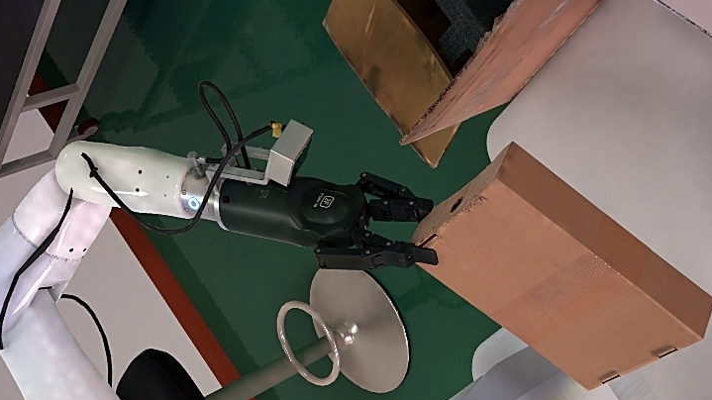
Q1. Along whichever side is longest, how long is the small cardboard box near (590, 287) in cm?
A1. 25.2

